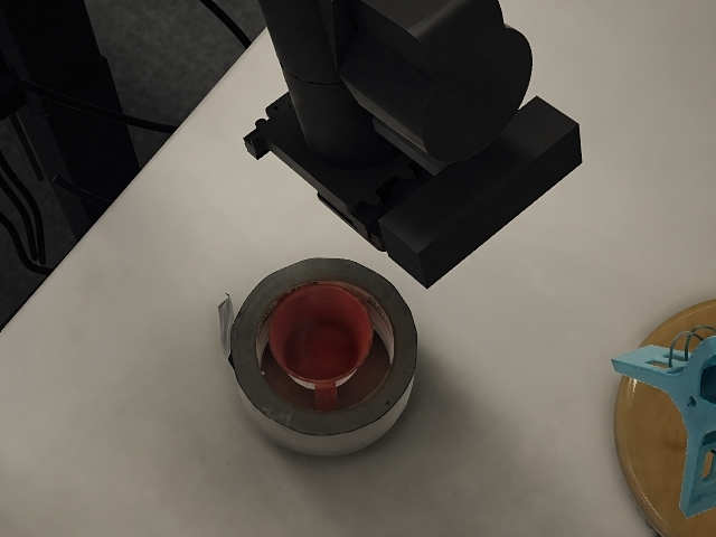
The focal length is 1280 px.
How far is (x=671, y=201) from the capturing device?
78.8 centimetres

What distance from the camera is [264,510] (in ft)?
2.349

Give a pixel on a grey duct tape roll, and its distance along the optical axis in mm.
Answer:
(288, 425), 683 mm

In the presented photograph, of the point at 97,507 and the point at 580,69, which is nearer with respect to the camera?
the point at 97,507

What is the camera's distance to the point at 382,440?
2.400 ft

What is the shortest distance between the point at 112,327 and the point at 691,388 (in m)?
0.361

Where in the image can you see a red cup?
(338, 338)

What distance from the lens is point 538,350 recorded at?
752 mm

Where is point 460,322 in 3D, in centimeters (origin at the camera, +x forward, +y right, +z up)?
(75.7, 6.0, -3.2)

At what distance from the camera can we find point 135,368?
74.4cm

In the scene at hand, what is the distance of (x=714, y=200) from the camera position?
0.789 m

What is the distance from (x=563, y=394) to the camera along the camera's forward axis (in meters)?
0.743

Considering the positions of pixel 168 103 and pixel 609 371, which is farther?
pixel 168 103

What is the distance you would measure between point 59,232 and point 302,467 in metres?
0.919

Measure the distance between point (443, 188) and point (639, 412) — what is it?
0.261 m

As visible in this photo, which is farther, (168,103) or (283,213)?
(168,103)

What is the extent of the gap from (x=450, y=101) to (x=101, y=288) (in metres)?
0.350

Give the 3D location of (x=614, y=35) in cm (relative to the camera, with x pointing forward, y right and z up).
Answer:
(83.0, 16.6, 15.1)

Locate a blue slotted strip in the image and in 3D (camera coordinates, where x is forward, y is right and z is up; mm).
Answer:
[694, 402], at (534, 140, -56)

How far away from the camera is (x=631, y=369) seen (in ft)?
1.886
